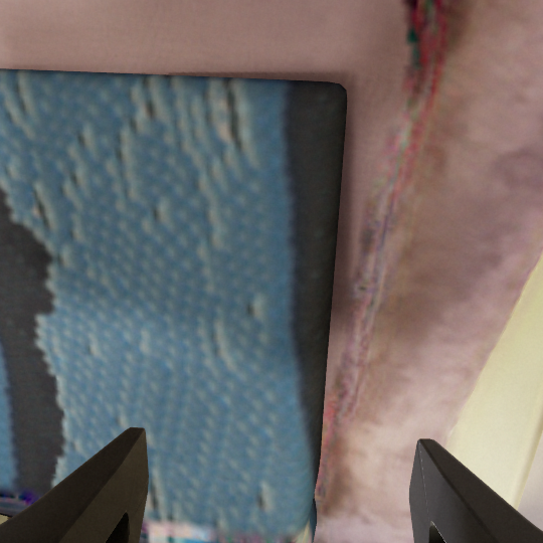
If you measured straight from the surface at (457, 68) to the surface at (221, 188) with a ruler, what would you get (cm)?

roughly 6.2 centimeters

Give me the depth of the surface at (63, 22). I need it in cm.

roughly 15.5 centimeters

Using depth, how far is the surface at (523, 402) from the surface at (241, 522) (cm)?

roughly 9.1 centimeters

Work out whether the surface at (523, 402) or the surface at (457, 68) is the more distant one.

the surface at (523, 402)

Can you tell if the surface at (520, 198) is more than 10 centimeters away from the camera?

yes

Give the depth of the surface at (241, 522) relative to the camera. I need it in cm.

roughly 18.3 centimeters

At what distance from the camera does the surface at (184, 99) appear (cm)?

roughly 15.2 centimeters

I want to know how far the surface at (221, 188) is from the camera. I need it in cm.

roughly 15.5 centimeters

